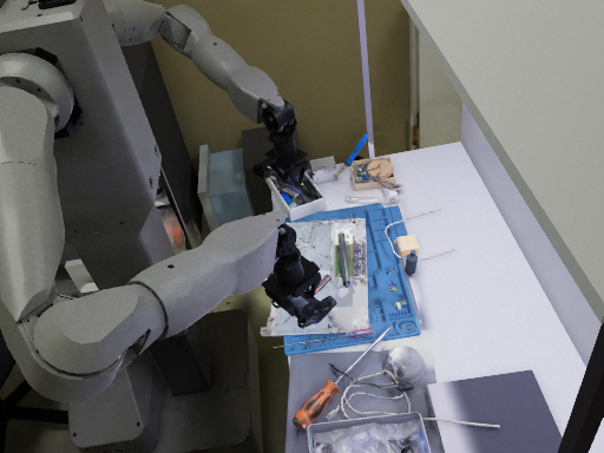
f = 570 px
### Report the point-to-point distance between point (325,58) and point (514,444). Measure in feet. Answer in a sentence.
I get 6.1 feet.

### what is distance of the small wooden box at (368,177) to the camera
Measure in feet. Answer in a sentence.
I'd say 5.2 feet.

### camera to the blue silicone mat at (380,299) distance pls
Measure in feet. Tell me briefly.
Roughly 4.3 feet.

### What's the z-distance of point (86,104) from the camera? Measure in feet. Answer in a sentence.
The depth is 3.5 feet.

### Say the depth of point (325,58). Measure in feet. Tell me briefly.
Around 8.1 feet.

### Give me the range from the camera to point (40,227). Measure in feet. Tell me briefly.
Close to 2.5 feet.

